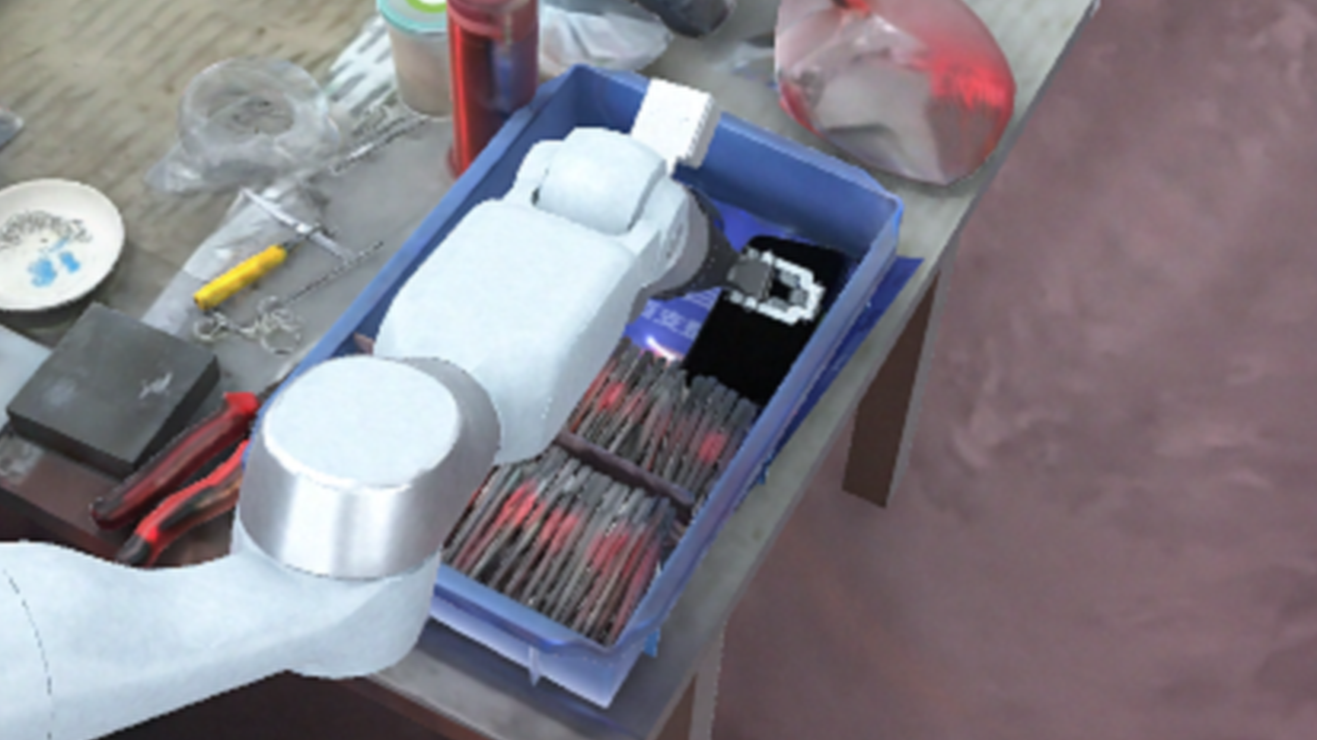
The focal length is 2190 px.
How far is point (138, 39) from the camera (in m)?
1.716
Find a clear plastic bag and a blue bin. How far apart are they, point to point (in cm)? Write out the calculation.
Clear plastic bag: at (228, 97), depth ≈ 164.0 cm
Blue bin: at (798, 180), depth ≈ 155.6 cm
Difference across the image ≈ 42.6 cm
Depth difference = 164.0 - 155.6 = 8.4 cm
Straight-line distance = √(difference across the image² + depth difference²) = √(42.6² + 8.4²) = 43.4 cm
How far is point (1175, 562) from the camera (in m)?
2.188
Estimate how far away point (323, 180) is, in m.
1.630
